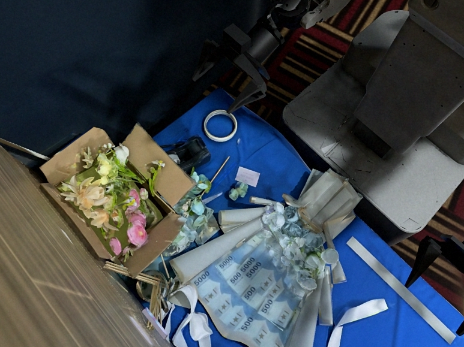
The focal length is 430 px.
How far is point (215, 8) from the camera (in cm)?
125.5
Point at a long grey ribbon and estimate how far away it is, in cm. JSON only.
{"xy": [429, 315], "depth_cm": 100.8}
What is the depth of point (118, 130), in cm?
120.1
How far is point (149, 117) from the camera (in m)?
1.321
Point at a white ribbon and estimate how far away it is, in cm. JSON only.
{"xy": [202, 329], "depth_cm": 96.0}
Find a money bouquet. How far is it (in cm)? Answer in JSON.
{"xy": [260, 266], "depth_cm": 100.4}
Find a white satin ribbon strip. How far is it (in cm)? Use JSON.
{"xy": [370, 310], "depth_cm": 100.3}
